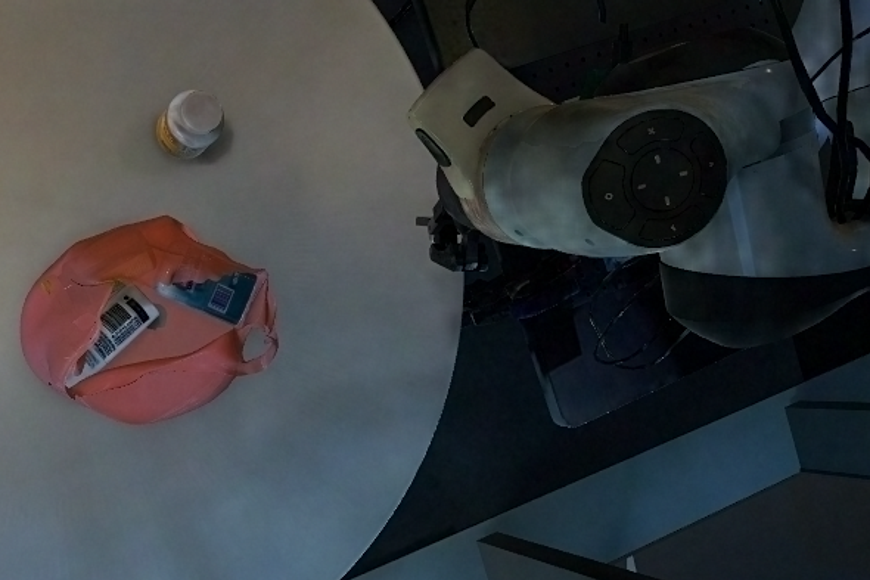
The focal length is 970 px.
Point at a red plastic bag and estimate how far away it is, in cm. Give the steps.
Position in the image: (121, 391)
Edges: (26, 362), (268, 281)
Size in the image = √((268 - 26)² + (362 - 281)²) = 255 px
True size ≈ 25.7 cm
Distance from the camera = focal length × true size / size in the image = 970 × 25.7 / 255 = 97.8 cm
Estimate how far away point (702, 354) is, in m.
1.29
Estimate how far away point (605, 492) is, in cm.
240.3
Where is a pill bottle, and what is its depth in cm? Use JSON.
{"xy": [165, 133], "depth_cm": 95.8}
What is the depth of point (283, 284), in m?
1.04
